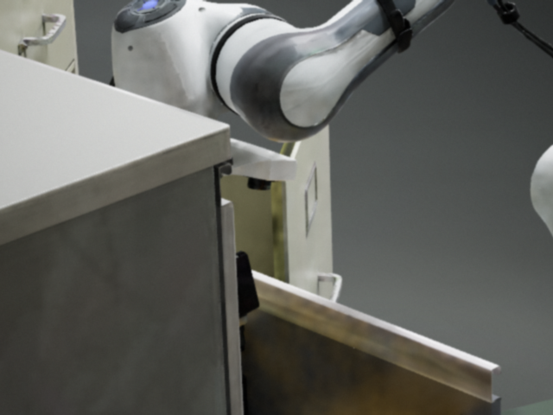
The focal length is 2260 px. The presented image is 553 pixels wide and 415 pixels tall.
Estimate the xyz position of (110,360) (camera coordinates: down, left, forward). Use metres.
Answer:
(0.120, 0.130, 1.774)

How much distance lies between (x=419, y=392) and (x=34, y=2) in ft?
2.173

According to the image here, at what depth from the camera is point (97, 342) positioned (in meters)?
1.759

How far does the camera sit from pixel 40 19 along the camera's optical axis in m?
2.561

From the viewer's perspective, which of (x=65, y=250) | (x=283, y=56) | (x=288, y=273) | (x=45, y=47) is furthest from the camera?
(x=45, y=47)

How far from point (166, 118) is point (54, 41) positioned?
83.2cm

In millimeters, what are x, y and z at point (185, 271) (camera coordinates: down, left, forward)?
(51, 73, 1808)

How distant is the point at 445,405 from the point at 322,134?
55.3cm

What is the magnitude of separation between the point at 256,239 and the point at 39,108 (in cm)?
94.1

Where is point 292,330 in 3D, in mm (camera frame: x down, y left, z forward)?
(127, -16, 2328)

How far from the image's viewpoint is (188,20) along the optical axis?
2.059 m

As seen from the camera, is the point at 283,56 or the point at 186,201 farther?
the point at 283,56

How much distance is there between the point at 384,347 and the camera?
7.324 ft

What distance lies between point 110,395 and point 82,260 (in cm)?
12.3

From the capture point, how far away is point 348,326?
2262mm

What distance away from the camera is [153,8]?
2062mm

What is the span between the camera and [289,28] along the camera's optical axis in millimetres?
2059

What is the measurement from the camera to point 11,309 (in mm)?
1688

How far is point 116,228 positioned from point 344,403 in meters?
0.619

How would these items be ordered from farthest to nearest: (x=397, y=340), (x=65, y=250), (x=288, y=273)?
(x=288, y=273), (x=397, y=340), (x=65, y=250)

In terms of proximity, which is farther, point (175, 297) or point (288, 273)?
point (288, 273)

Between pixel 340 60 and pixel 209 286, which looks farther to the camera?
pixel 340 60

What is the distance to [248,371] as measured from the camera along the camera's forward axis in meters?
2.402
